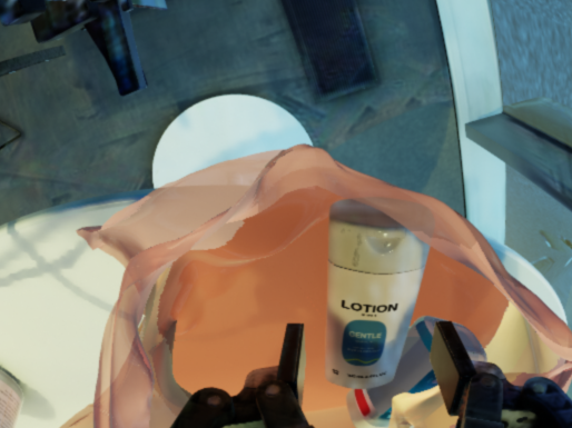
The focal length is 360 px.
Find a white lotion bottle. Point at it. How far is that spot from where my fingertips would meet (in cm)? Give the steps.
Where the fingertips would meet: pixel (368, 336), depth ≈ 15.8 cm
White lotion bottle: pixel (362, 335), depth ≈ 18.1 cm
Ahead = object depth − fingertip depth = 18.1 − 15.8 = 2.3 cm
Right of the fingertips ≈ -0.1 cm
Down from the fingertips ≈ 0.5 cm
Total distance = √(ahead² + right² + down²) = √(2.3² + (-0.1)² + 0.5²) = 2.4 cm
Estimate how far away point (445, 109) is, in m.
1.261
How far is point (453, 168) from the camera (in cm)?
142.0
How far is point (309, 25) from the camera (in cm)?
99.5
